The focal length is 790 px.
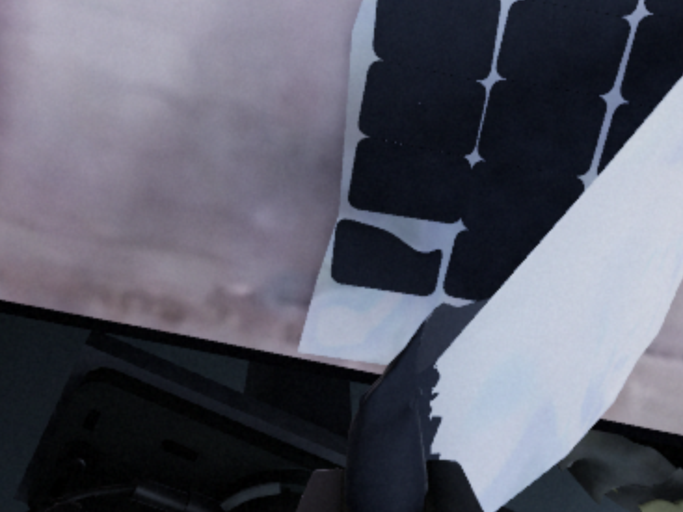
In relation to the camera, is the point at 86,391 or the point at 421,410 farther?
the point at 86,391

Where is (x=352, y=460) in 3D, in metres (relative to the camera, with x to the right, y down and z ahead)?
(0.001, 0.023, 0.090)

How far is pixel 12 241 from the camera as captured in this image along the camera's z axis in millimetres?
280

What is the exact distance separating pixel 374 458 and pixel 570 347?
0.084 metres

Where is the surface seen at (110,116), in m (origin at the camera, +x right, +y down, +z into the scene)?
(-0.078, -0.047, 0.263)

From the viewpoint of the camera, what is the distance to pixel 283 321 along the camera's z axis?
0.969 ft

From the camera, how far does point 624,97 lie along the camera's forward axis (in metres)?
0.262

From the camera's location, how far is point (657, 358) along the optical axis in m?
0.305

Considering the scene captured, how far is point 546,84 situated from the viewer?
0.852 feet

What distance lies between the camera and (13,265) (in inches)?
11.18

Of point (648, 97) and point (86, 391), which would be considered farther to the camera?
point (86, 391)

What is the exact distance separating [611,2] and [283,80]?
0.107 m

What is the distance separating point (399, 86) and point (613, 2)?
0.072 metres

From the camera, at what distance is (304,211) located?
0.278 m

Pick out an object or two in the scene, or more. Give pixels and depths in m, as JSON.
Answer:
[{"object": "white sheet", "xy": [464, 269], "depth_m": 0.285}]

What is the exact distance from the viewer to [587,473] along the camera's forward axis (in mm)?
536
